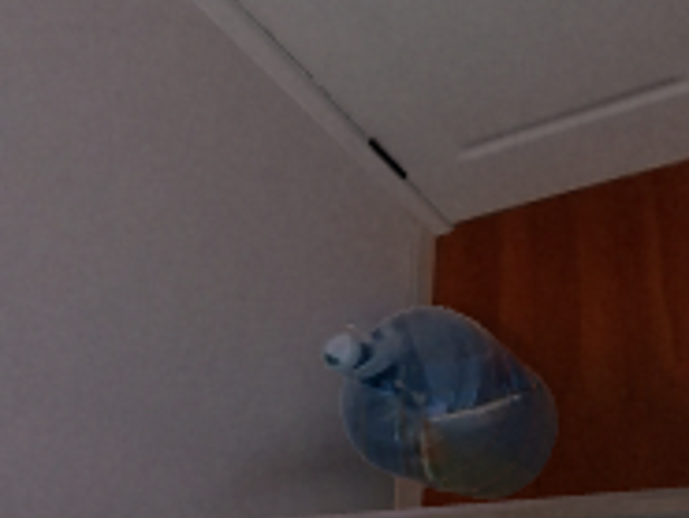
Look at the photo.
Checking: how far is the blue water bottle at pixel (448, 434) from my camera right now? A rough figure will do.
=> 79 centimeters.
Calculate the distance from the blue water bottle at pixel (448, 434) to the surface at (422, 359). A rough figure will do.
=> 11 centimeters.
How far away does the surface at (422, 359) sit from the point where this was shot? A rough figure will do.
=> 82 centimeters.
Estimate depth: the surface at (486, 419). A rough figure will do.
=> 81 centimeters.
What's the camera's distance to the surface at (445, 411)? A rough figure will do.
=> 79 centimeters.
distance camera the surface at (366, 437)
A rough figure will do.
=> 84 centimeters.
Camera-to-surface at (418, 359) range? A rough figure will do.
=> 82 centimeters.
